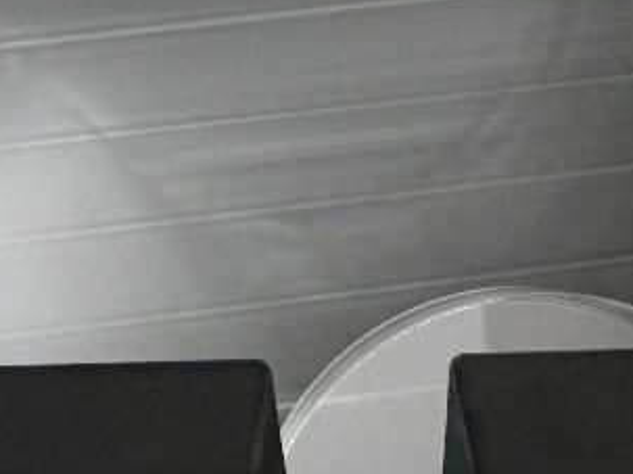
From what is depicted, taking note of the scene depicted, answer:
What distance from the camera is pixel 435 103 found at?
0.187 meters

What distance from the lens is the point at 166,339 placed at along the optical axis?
0.607 ft

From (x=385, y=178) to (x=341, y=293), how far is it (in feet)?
0.067

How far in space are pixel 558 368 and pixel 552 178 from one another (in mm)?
140

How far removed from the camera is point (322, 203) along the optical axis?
186 millimetres

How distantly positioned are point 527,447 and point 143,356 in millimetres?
142

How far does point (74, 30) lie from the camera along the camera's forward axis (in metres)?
0.183

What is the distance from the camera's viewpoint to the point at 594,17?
0.188 meters

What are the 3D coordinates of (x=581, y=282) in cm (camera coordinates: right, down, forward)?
(4.5, 0.8, 18.9)

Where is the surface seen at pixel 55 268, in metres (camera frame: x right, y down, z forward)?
(-0.042, 0.005, 0.184)

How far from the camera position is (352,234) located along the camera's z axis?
187mm

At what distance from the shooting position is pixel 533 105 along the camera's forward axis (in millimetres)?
188

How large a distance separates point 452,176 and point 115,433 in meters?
0.142

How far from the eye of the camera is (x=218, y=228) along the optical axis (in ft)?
0.608

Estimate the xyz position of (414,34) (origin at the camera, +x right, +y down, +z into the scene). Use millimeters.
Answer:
(16, -34, 187)

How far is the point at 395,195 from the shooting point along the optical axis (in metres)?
0.187
